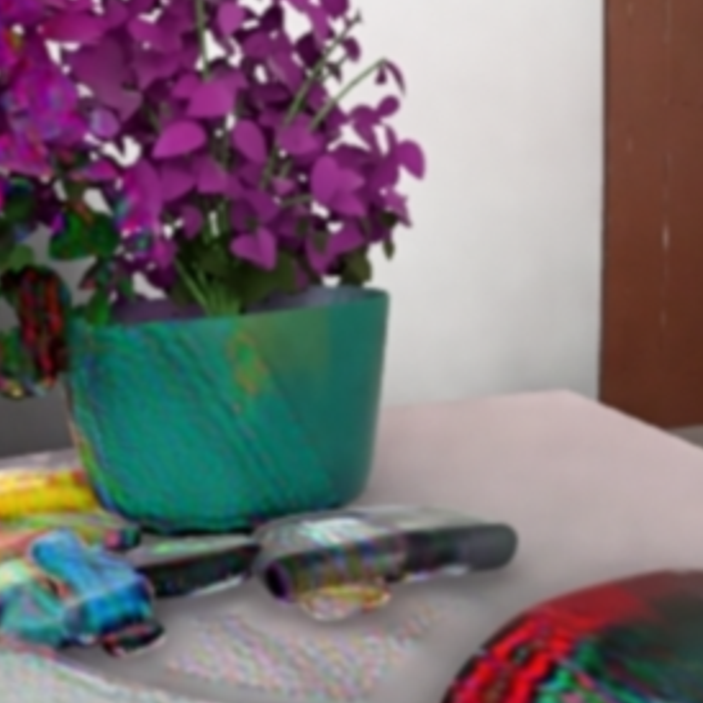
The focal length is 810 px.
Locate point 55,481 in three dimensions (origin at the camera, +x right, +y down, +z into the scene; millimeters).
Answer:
(-149, 59, 385)

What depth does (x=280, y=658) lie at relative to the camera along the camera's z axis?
10.15 inches

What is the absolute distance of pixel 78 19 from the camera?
0.335 m

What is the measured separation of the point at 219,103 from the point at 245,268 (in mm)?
95

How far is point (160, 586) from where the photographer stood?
0.961ft

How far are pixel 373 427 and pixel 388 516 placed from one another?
0.078 meters

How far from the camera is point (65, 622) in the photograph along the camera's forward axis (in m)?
0.258

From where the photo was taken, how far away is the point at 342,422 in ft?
1.262

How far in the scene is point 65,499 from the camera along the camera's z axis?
0.386 meters

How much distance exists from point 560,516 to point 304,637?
0.509ft

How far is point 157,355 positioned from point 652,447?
12.02 inches

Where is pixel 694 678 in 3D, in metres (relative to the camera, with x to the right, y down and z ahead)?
(0.097, 0.094, 0.205)

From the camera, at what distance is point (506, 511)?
38.2 centimetres

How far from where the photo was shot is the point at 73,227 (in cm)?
33.2

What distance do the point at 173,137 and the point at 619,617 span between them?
0.280 m

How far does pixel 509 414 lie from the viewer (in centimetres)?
57.9

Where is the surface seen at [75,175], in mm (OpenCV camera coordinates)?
(-114, -74, 320)
